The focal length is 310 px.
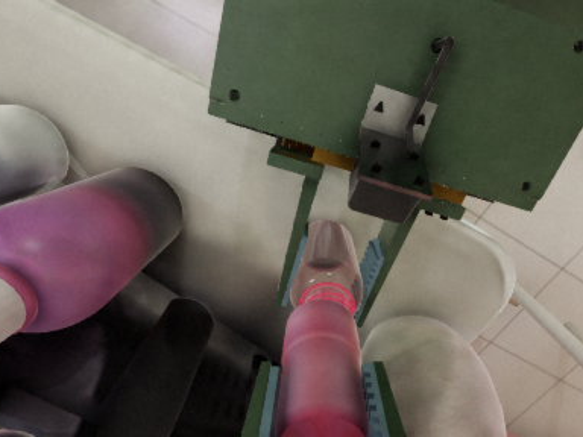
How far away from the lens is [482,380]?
0.188 m

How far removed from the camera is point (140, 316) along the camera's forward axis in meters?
0.222

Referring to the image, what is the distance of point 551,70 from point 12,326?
0.754ft

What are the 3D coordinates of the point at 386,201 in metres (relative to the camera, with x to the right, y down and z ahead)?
(0.035, -0.006, 0.111)

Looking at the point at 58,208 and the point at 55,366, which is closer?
the point at 58,208

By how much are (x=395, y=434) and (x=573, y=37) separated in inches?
6.07

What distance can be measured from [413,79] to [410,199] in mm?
51

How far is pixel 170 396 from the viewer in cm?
18.1

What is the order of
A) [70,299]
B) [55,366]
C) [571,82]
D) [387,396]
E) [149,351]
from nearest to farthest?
[387,396]
[571,82]
[70,299]
[55,366]
[149,351]

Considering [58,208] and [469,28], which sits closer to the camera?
[469,28]

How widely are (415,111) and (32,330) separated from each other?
7.27 inches

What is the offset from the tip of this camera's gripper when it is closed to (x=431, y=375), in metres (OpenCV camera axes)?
(0.074, 0.033, 0.069)

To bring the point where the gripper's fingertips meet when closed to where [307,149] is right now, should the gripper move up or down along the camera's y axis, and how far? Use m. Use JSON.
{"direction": "up", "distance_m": 0.096}

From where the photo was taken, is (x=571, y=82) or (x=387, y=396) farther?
(x=571, y=82)

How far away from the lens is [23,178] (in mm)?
193

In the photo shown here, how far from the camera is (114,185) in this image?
184mm

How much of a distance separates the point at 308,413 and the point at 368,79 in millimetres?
120

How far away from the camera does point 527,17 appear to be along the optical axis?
4.33 inches

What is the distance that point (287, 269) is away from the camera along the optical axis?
0.167 meters

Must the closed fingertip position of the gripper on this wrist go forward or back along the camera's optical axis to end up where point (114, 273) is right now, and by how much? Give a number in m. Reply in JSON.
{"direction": "forward", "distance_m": 0.043}

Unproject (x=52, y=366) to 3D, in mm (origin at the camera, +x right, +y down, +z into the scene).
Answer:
(-118, 74, 166)

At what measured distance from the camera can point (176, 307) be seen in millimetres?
241

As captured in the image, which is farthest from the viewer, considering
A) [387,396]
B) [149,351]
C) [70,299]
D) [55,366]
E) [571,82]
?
[149,351]

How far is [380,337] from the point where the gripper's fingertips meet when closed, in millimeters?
126

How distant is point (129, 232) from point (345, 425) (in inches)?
5.40

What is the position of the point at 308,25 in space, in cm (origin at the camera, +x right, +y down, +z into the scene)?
(0.7, -7.4, 11.8)

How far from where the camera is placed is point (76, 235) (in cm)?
14.3
